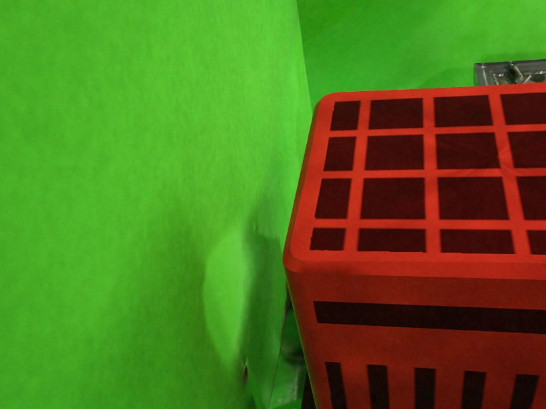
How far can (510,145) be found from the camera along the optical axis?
622 millimetres

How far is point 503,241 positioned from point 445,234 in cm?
5.0

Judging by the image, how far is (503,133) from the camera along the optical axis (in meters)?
0.64

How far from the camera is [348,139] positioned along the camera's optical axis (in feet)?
2.22

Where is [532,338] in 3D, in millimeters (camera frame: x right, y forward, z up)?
(247, 559, -127)

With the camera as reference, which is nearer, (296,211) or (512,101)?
(296,211)

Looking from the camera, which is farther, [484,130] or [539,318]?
[484,130]

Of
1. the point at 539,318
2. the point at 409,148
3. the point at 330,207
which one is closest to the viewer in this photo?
the point at 539,318

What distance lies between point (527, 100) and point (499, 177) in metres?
0.14

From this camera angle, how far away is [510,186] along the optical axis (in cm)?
57.7

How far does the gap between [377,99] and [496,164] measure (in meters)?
0.18

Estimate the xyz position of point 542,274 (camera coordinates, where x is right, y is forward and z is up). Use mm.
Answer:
(231, 503, -60)

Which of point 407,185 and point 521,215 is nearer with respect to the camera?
point 521,215

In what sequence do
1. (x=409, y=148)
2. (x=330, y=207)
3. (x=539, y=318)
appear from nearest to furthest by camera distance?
(x=539, y=318) → (x=330, y=207) → (x=409, y=148)

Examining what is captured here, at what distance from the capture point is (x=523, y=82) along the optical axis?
1432 mm

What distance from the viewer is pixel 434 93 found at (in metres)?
0.72

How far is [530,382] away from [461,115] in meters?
0.30

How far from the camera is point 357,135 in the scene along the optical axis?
2.227 feet

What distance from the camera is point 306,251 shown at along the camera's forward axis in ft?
1.83

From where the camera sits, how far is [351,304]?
571 millimetres

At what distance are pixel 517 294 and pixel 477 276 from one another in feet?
0.13

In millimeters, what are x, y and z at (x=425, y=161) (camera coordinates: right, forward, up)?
(164, 625, 46)

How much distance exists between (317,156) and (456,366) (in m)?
0.27
